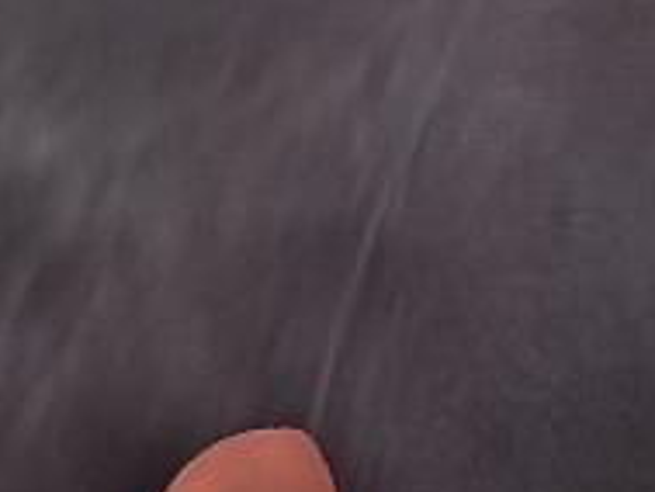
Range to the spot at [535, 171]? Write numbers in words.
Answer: twenty-five centimetres
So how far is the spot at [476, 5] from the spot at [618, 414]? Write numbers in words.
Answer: twenty-three centimetres
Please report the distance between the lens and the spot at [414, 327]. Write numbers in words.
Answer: nineteen centimetres
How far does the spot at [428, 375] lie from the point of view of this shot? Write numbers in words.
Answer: eighteen centimetres
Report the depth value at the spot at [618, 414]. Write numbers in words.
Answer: eighteen centimetres
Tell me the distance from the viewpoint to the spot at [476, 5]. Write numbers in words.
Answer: thirty-three centimetres
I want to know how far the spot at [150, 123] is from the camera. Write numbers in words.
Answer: twenty-five centimetres
